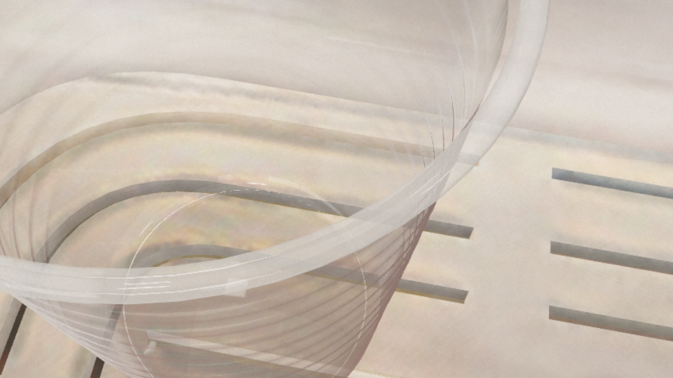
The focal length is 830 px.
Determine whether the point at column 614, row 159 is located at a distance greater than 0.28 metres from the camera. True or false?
False
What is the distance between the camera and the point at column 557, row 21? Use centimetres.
16.5 centimetres, roughly.
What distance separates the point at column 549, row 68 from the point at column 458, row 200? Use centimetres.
My estimate is 3.8 centimetres.
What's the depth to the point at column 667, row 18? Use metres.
0.161 metres.
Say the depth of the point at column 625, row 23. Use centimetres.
Estimated at 16.3 centimetres.
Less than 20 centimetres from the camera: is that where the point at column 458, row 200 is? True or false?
True
